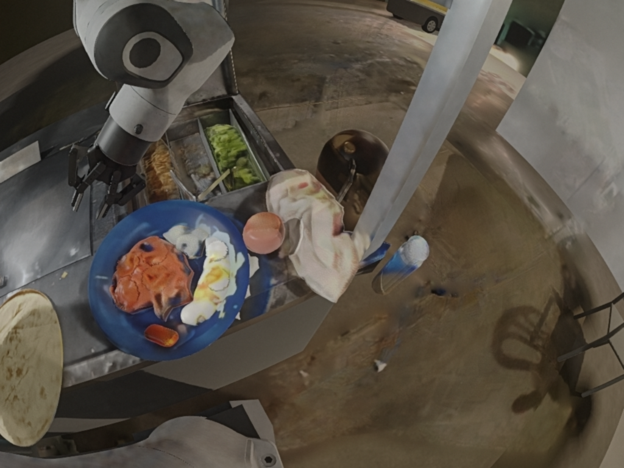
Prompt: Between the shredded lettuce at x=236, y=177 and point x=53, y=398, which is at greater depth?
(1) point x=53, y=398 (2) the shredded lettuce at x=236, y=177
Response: 2

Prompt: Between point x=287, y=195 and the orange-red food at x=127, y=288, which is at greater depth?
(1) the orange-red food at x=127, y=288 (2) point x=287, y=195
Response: 2

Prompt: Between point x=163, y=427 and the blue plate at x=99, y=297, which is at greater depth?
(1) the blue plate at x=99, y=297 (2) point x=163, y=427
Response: 1

